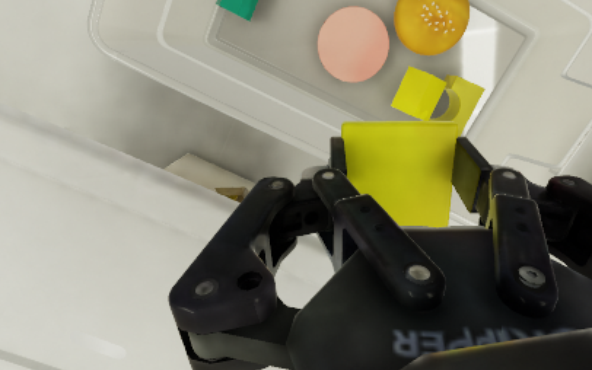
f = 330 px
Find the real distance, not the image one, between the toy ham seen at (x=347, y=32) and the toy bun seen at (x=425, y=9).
about 7.0 cm

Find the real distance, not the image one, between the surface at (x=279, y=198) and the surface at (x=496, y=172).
about 8.1 cm

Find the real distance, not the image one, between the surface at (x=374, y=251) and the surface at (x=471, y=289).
about 2.5 cm

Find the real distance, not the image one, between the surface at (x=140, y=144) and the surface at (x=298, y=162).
about 16.3 cm

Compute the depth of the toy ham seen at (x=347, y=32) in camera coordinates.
about 29.0 cm

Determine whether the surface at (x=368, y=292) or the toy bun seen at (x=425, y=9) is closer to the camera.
the surface at (x=368, y=292)

